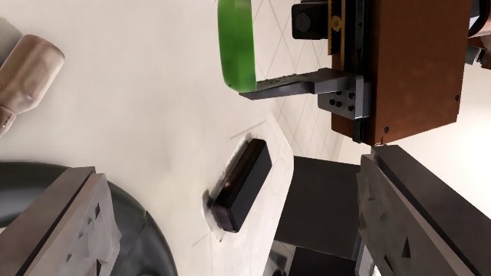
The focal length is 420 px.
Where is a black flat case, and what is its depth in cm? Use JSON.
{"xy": [244, 179], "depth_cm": 61.0}
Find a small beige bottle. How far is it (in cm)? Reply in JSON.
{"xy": [31, 54], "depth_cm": 29.4}
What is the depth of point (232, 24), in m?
0.204
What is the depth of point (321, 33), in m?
0.286
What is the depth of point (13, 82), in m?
0.285
